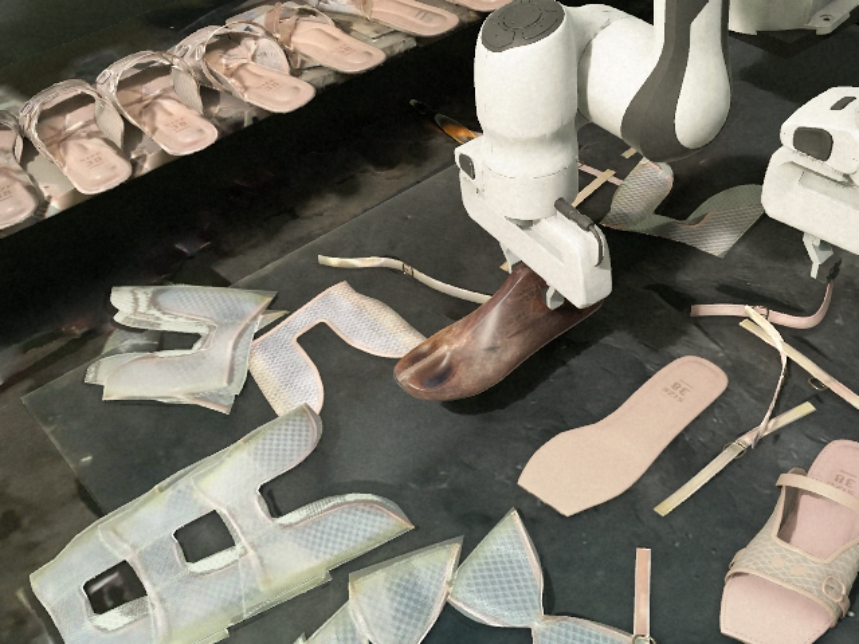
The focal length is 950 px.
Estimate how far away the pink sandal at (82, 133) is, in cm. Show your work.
Actual size ≈ 9.2 cm
Opposite edges: (55, 162), (112, 104)
Size in pixels = √((112 - 55)² + (162 - 104)²) = 81 px
Depth = focal length · actual size / size in pixels = 950 · 9.2 / 81 = 107.9 cm
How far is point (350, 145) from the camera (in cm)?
143.2
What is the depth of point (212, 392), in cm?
107.3
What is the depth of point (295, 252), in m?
1.249
